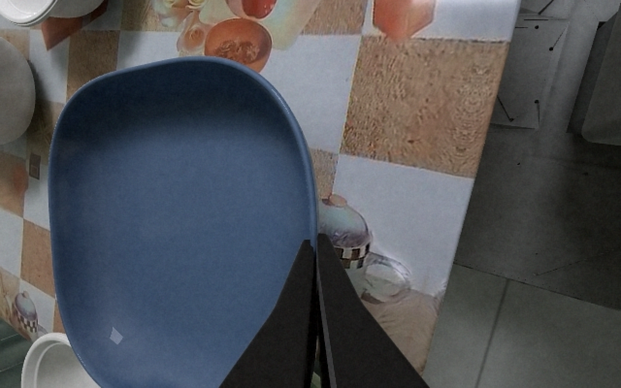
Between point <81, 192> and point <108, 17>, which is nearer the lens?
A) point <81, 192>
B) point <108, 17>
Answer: A
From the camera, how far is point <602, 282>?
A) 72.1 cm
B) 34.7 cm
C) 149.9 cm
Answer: B
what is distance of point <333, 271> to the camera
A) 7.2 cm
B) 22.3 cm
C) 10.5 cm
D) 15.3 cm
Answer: A
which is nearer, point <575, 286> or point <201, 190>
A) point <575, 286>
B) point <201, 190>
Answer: B
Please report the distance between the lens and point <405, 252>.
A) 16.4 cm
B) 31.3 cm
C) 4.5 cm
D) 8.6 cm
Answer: A
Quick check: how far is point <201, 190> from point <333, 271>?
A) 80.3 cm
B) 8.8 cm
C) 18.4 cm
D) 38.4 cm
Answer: B
